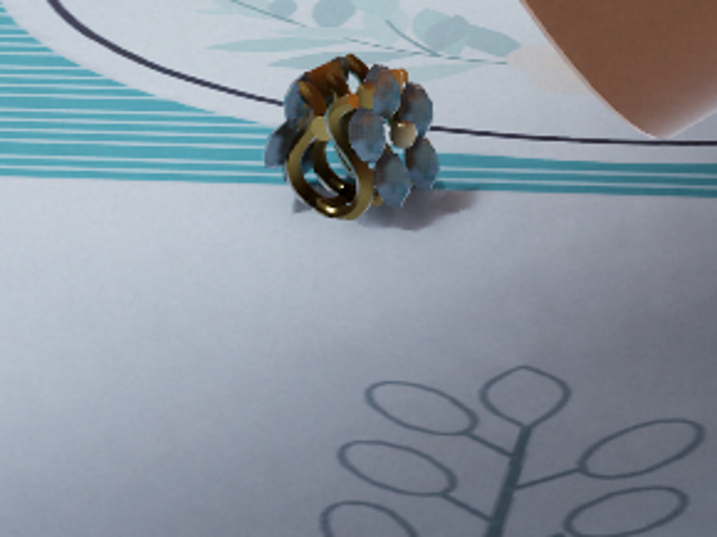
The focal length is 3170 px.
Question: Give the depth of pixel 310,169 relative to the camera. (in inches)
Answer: 14.5

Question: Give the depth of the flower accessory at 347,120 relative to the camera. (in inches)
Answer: 14.0

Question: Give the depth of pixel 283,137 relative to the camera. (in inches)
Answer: 14.1

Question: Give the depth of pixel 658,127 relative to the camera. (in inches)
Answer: 12.3

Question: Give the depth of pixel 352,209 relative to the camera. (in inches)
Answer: 14.0

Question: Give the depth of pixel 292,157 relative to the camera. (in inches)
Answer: 14.2

